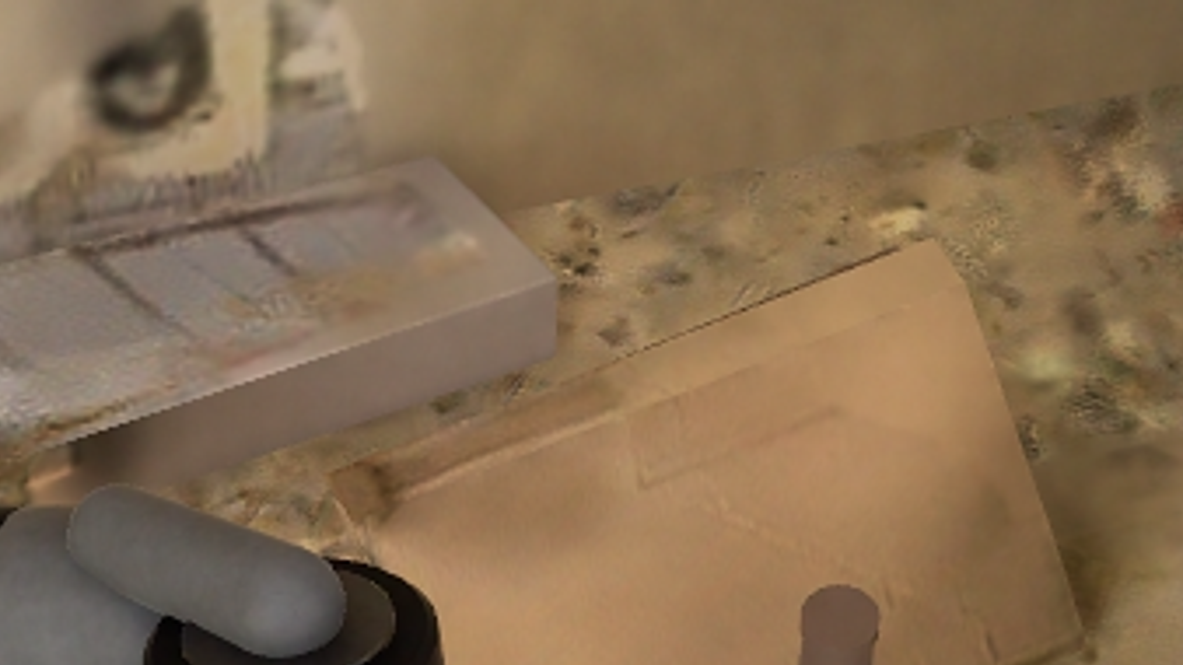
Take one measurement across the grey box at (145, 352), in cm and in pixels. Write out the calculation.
True size ≈ 9.5 cm
Edge pixels: (115, 235), (178, 482)
Size in pixels = √((178 - 115)² + (482 - 235)²) = 255 px
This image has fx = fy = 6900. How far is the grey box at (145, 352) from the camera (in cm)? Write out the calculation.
Distance = focal length × true size / size in pixels = 6900 × 9.5 / 255 = 257.1 cm
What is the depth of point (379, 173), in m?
2.570
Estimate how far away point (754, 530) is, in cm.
239.2
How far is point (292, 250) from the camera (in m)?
2.549
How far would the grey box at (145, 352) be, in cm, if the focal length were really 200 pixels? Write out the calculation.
Distance = focal length × true size / size in pixels = 200 × 9.5 / 255 = 7.5 cm
